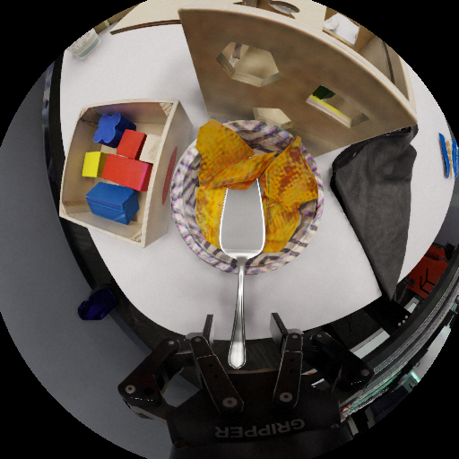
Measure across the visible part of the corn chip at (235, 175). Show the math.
True span ≈ 6.6 cm
Endpoints: (204, 190), (267, 161)
Apparent span = √((267 − 204)² + (190 − 161)²) = 69 px
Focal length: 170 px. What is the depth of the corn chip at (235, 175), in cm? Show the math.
Depth = focal length × true span / apparent span = 170 × 6.6 / 69 = 16.3 cm
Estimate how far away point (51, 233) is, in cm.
73.4
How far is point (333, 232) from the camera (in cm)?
19.2
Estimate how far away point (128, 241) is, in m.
0.13
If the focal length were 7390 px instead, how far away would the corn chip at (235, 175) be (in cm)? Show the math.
Depth = focal length × true span / apparent span = 7390 × 6.6 / 69 = 706.9 cm
